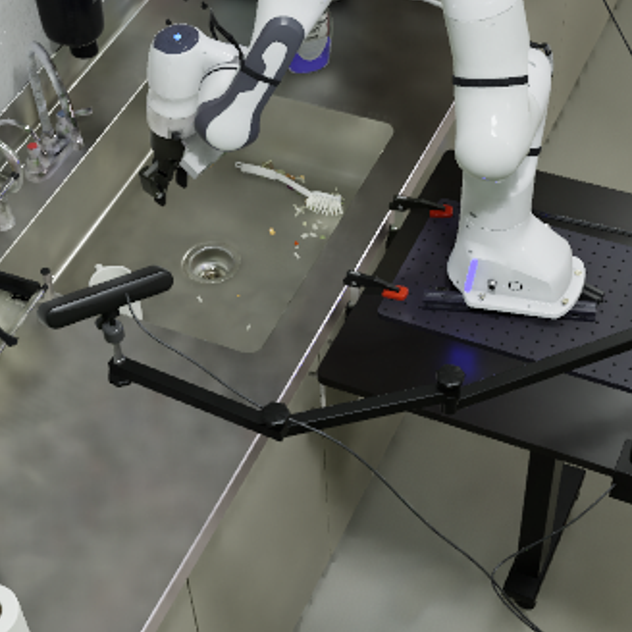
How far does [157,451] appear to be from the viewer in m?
2.162

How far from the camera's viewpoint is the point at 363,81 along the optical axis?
2769 mm

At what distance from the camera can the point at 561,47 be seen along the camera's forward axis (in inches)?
143.23

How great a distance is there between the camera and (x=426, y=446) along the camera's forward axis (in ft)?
10.606

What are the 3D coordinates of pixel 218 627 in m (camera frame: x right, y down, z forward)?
(-0.167, 0.533, 2.345)

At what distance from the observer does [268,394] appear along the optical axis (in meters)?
2.233

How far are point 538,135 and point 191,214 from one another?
2.883 ft

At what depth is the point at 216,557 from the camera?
223.4 centimetres

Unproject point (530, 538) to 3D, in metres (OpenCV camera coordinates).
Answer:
(0.431, 0.448, 2.785)

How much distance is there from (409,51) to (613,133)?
1297 millimetres

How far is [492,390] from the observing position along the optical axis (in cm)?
180.3

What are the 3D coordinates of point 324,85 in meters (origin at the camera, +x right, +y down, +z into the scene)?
(0.016, -0.459, 2.766)

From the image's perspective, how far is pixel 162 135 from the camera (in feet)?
7.223

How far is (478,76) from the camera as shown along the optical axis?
6.476 feet

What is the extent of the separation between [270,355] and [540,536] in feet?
2.629

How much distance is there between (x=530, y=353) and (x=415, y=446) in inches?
40.48
